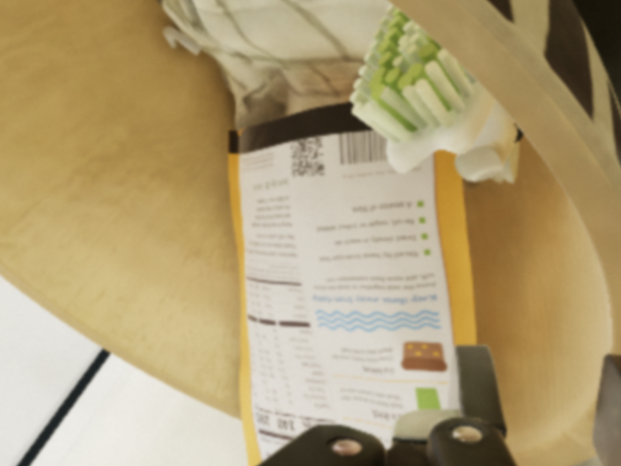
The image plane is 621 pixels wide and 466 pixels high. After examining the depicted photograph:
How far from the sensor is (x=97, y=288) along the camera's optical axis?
0.385 metres

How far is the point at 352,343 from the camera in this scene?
31.0 centimetres

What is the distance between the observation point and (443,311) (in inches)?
11.42

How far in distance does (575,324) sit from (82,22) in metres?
0.247

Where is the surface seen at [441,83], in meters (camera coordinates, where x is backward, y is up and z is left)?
(-0.207, 0.042, -0.037)

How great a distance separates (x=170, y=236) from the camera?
0.398 meters

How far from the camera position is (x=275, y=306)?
0.332m

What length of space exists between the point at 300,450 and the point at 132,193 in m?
0.301

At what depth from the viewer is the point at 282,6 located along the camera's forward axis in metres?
0.283

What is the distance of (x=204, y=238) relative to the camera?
40.1cm

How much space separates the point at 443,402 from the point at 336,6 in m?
0.157

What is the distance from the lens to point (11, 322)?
794 mm

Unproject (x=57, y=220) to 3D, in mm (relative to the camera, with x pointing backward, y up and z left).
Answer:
(-376, 6, 119)

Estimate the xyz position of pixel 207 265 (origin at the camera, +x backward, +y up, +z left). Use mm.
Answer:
(-401, -17, 52)

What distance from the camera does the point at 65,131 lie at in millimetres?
367
